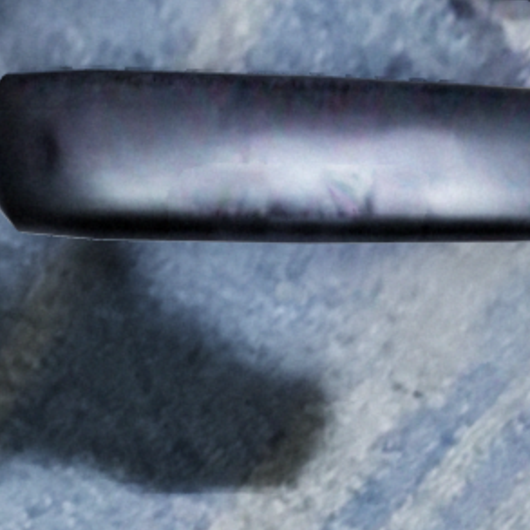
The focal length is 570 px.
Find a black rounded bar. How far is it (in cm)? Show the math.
Location: (147, 132)
Edge pixels: (309, 244), (314, 76)
Apparent size = √((314 - 309)² + (244 - 76)²) = 168 px
Physical size ≈ 4.4 cm
Distance from the camera = focal length · physical size / apparent size = 570 · 4.4 / 168 = 14.9 cm
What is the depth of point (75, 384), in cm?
18.3
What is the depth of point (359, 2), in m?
0.156
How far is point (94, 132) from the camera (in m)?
0.143
